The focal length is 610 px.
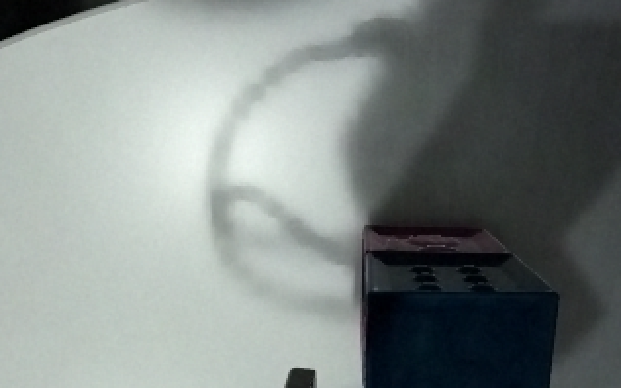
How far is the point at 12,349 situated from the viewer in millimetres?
289

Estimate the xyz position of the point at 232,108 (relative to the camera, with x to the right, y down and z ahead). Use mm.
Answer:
(-31, -33, 268)

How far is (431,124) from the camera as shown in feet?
0.861

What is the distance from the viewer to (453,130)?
0.262m

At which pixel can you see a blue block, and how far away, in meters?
(475, 336), 0.164 meters

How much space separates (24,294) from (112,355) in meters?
0.047

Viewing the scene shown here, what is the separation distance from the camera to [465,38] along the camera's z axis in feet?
0.845

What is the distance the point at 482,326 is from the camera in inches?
6.46

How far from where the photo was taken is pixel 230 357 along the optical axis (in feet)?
0.923

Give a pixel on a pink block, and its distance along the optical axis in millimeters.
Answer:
(424, 240), 244 millimeters

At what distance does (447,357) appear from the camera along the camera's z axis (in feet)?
0.544

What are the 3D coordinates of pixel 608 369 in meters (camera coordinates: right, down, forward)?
(0.142, 0.083, 0.268)

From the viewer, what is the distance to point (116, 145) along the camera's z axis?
0.274m
